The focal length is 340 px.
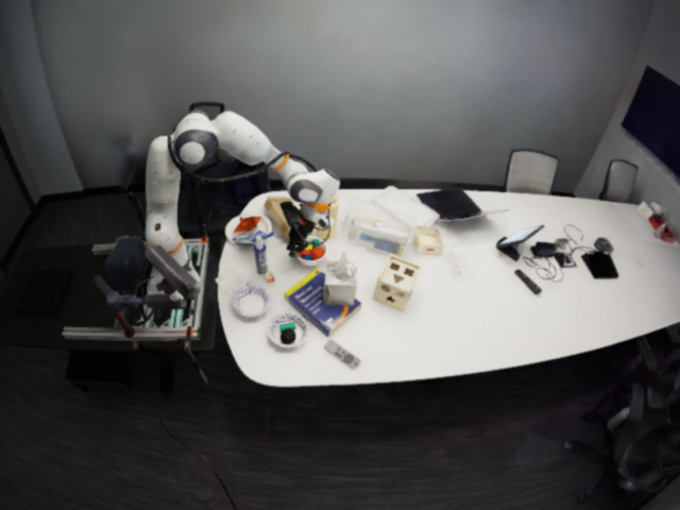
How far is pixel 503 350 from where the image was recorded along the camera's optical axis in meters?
1.248

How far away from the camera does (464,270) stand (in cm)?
153.3

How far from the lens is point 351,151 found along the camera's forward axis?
2.937 m

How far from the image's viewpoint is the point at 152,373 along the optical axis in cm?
176.7

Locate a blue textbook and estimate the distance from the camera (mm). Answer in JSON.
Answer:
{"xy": [313, 306], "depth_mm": 1267}

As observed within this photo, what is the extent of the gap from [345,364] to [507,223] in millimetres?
1299

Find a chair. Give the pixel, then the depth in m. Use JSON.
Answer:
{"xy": [632, 447], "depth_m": 1.090}

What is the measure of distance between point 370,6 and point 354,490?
10.031 ft

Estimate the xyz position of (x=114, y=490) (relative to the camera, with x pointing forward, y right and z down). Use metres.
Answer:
(1.239, -1.218, 1.269)

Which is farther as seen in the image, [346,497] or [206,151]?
[346,497]

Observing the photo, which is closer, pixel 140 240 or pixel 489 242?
pixel 140 240

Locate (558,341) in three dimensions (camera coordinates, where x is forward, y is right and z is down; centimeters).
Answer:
(128.8, 98.6, 39.1)

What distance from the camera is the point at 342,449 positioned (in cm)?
161.7

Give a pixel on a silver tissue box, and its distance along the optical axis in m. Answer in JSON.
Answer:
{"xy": [334, 288], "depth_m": 1.203}

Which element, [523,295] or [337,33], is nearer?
[523,295]

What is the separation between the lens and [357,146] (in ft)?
9.526

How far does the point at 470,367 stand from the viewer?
1.189 metres

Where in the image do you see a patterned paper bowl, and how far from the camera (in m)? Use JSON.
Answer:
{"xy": [259, 300], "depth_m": 1.312}

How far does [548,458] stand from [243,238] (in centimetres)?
217.3

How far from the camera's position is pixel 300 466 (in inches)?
60.22

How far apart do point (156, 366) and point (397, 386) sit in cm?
146.8
